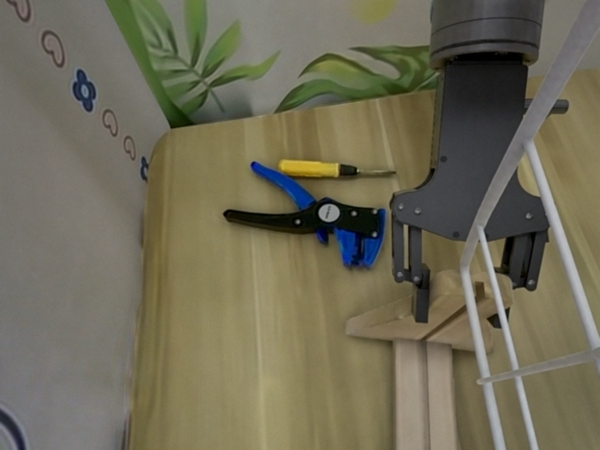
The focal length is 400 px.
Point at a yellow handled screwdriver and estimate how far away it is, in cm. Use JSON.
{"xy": [290, 164], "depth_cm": 45.9}
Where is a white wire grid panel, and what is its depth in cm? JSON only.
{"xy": [573, 45], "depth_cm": 6.7}
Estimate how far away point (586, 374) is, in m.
0.358
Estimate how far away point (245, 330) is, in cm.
40.4
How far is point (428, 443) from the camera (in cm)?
32.9
